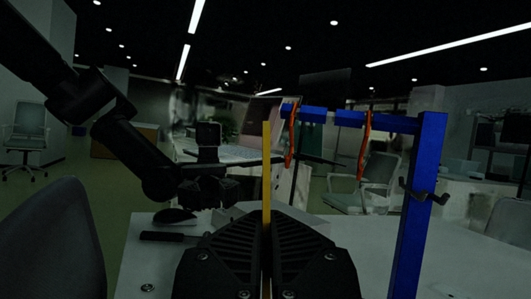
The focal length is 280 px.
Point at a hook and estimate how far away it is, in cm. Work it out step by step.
Location: (291, 131)
Edges: (287, 169), (295, 102)
Span in the image = sqrt((295 - 287)^2 + (169 - 102)^2) = 67 px
Physical span: about 9.8 cm
Depth = focal length * physical span / span in the image = 280 * 9.8 / 67 = 41.0 cm
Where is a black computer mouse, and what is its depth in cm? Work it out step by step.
Location: (167, 217)
Edges: (153, 216), (196, 216)
Span in the image = 196 - 153 = 43 px
Physical span: about 10.7 cm
Depth = focal length * physical span / span in the image = 280 * 10.7 / 43 = 69.7 cm
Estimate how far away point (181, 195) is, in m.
0.39
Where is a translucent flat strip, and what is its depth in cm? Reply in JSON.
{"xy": [439, 287], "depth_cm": 57.2}
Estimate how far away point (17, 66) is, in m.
0.49
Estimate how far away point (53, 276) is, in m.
0.31
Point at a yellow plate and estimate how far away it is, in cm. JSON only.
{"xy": [265, 267], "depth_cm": 13.5}
